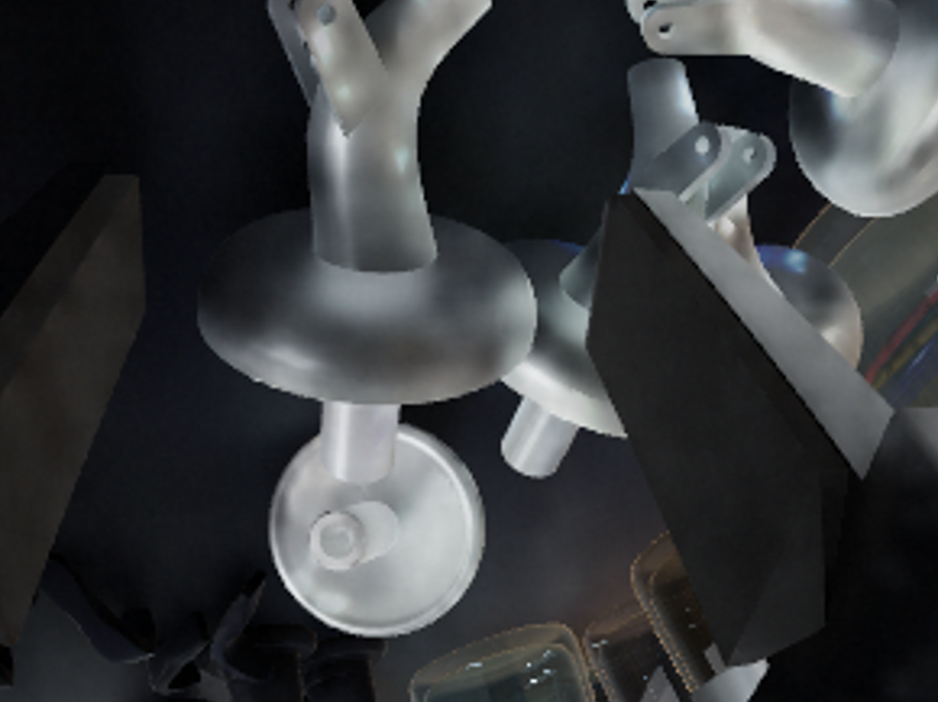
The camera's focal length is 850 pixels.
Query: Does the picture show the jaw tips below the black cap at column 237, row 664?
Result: no
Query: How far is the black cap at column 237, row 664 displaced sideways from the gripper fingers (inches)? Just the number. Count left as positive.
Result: +1.1
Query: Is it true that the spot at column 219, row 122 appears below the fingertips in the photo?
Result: no
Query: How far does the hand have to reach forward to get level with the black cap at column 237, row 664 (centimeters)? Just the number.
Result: 5.5
